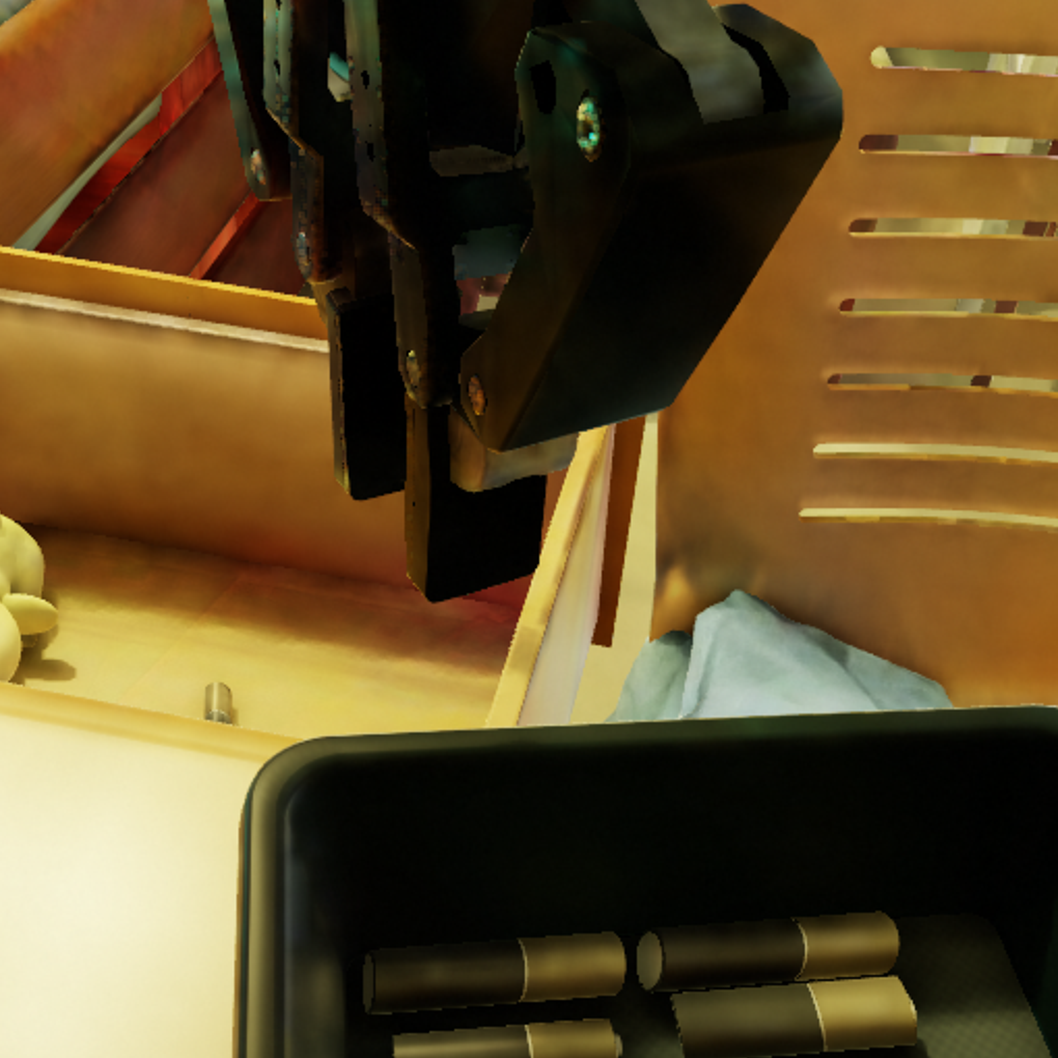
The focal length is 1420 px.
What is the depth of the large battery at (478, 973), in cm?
27.4
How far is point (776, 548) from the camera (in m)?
0.83
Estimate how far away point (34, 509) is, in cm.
63.4
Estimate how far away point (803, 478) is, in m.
0.80
